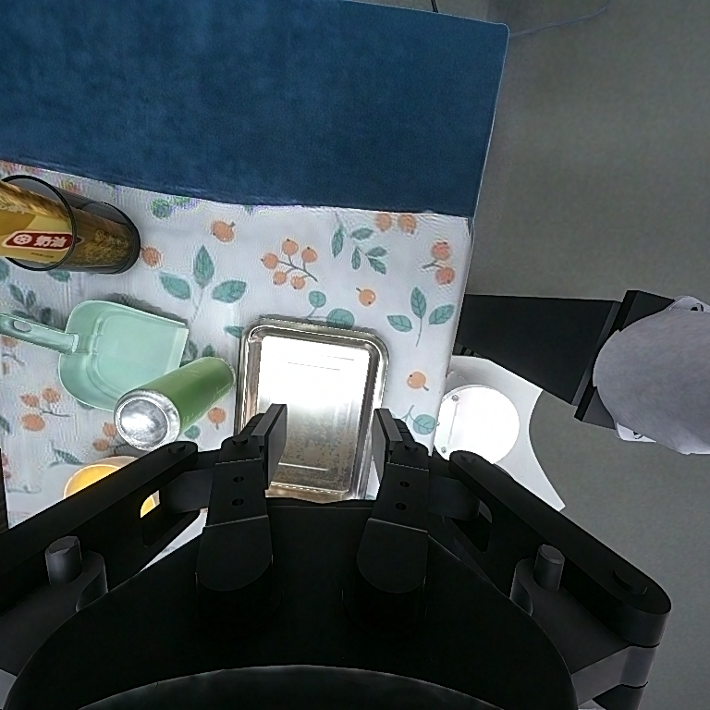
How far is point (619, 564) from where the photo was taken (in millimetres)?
66

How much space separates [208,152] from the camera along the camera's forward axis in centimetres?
35.8

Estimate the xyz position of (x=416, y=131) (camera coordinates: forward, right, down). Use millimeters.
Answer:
(350, 69, -249)

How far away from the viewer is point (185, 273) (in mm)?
384

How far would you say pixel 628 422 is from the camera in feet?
1.24

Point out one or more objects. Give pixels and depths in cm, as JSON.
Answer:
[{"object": "green dustpan", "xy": [108, 364], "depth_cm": 40.7}, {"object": "green can", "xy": [136, 414], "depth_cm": 27.8}]

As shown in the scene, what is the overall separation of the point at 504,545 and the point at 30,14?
616 millimetres

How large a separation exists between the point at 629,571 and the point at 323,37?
0.47 meters

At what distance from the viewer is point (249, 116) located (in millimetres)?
350

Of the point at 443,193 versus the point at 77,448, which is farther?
the point at 77,448

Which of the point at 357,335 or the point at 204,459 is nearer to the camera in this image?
the point at 204,459

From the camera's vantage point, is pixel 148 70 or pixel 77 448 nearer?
pixel 148 70

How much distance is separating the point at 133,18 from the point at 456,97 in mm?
353

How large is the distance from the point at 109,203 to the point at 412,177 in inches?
13.79

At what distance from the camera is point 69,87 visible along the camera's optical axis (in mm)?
346

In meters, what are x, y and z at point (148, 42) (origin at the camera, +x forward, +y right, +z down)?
(0.336, -0.222, -0.336)

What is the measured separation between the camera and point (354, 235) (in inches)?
14.67

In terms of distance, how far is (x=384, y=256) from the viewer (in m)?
0.38
